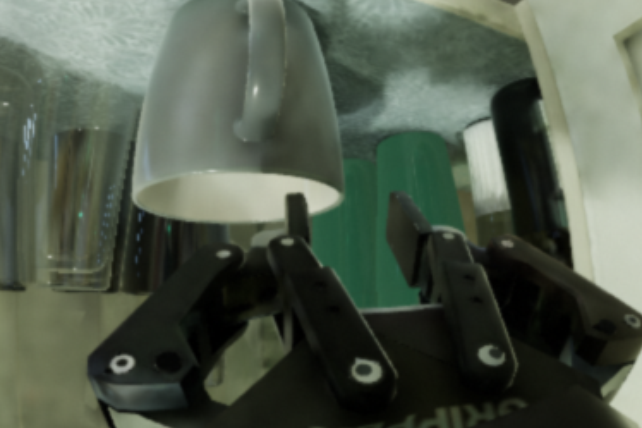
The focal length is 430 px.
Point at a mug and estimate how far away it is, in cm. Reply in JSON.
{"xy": [215, 54], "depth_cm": 16.7}
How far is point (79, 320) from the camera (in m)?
0.377
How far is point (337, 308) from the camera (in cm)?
9.0
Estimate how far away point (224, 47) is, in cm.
16.8
